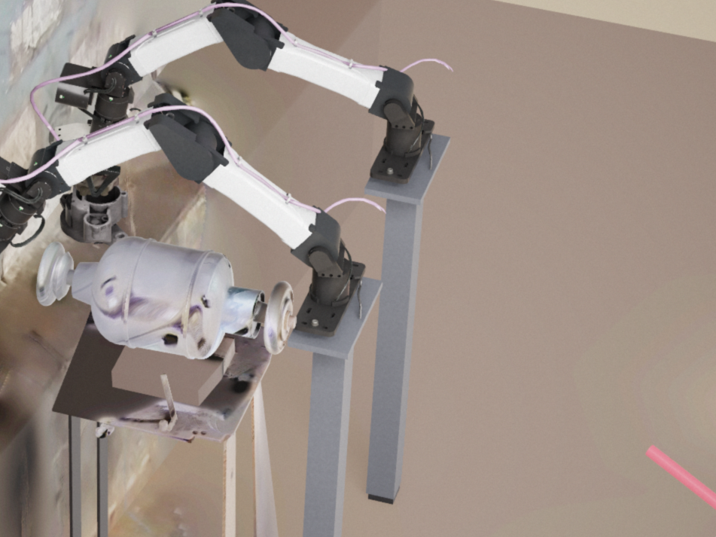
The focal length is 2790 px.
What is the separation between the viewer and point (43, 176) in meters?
4.45

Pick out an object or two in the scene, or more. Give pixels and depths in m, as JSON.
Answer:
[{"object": "grey bench grinder", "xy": [150, 318], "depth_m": 4.315}]

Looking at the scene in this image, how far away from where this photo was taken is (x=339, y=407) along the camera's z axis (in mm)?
4699

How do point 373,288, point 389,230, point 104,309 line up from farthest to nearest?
point 389,230 > point 373,288 > point 104,309

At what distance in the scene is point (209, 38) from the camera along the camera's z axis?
4838 millimetres

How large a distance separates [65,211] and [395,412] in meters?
0.73

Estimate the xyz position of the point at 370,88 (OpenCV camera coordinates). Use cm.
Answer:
(2.2, -31.3, 485.8)

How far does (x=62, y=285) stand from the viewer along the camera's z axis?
4.40 metres

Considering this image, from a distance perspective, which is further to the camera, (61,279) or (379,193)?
(379,193)

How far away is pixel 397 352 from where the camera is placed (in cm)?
519.5

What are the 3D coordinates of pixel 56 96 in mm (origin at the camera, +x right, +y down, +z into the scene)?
(-534, -304, 4941)

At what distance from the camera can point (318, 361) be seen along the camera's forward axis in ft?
15.27

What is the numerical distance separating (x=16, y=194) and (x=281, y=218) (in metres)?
0.42

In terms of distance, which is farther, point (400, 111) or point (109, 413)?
point (400, 111)

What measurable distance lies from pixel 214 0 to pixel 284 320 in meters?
0.76

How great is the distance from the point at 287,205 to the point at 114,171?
23.33 inches

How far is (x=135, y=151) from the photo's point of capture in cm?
442.7

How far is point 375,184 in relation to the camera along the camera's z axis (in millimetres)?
4918
